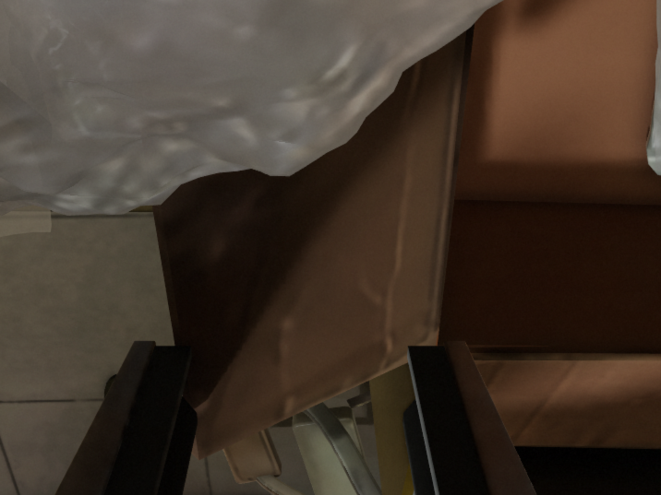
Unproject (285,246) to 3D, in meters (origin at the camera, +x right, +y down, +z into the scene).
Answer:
(-0.010, 0.000, 0.165)

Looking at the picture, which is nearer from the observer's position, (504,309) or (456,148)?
(456,148)

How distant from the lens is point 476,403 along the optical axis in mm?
137

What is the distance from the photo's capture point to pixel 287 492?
1212mm

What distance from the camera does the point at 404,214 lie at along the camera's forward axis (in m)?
0.194

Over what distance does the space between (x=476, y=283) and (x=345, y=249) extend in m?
0.101

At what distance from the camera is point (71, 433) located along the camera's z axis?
4.657 ft

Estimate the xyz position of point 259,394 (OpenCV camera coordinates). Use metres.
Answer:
(-0.017, 0.036, 0.181)

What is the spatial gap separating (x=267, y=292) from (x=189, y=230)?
31mm

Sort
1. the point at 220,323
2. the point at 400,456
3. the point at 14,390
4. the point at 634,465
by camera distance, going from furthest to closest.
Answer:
1. the point at 14,390
2. the point at 400,456
3. the point at 634,465
4. the point at 220,323

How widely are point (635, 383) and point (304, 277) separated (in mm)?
148

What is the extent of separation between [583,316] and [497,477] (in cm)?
14.9

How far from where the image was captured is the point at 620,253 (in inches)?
11.47

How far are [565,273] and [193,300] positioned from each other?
0.169 metres

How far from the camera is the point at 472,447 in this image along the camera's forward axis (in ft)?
0.417

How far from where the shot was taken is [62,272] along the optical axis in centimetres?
122.1

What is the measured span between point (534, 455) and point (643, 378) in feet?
0.336

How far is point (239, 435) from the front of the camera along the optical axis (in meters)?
0.183

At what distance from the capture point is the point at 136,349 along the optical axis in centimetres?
15.2

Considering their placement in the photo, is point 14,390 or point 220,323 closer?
point 220,323

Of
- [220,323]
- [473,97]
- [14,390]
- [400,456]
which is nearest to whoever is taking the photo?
[220,323]

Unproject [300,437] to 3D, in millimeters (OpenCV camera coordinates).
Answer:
(-38, 244, 960)
